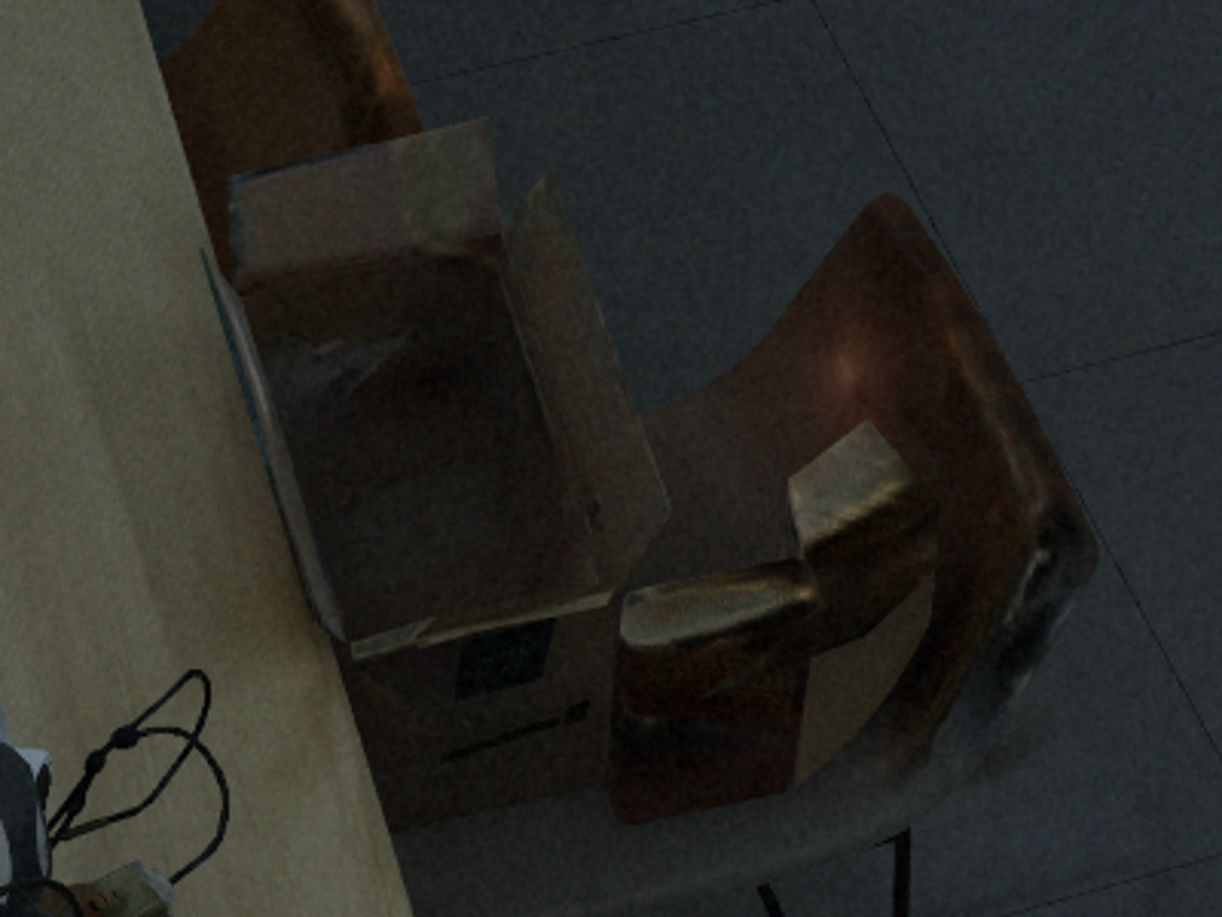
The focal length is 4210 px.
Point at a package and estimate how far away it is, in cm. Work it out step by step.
Pixel: (667, 744)
Edge pixels: (614, 681), (803, 699)
Size in pixels = √((803 − 614)² + (699 − 681)²) = 190 px
Actual size ≈ 14.5 cm
Distance = focal length × actual size / size in pixels = 4210 × 14.5 / 190 = 321.3 cm
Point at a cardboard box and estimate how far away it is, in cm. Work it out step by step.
Pixel: (426, 386)
Edge pixels: (364, 147), (561, 794)
Size in pixels = √((561 − 364)² + (794 − 147)²) = 676 px
Actual size ≈ 50.6 cm
Distance = focal length × actual size / size in pixels = 4210 × 50.6 / 676 = 315.1 cm
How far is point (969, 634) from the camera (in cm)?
313.7
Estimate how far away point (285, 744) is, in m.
2.889
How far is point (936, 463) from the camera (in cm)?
319.1
